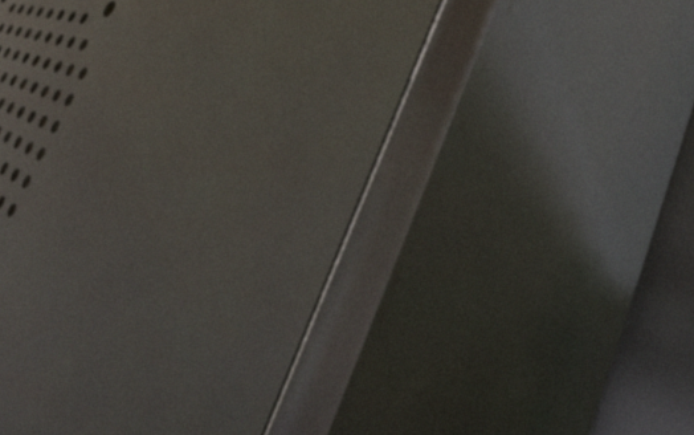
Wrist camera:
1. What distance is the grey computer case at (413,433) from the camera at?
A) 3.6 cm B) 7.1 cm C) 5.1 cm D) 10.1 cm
D) 10.1 cm
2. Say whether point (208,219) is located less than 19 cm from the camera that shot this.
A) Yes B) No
A) Yes
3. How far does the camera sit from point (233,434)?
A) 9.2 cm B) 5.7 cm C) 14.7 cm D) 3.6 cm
A) 9.2 cm
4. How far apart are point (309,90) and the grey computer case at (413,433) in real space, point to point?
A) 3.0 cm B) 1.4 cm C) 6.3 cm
C) 6.3 cm
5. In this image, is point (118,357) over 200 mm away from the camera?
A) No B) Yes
A) No
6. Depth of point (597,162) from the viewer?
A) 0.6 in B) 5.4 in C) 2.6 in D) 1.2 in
B) 5.4 in
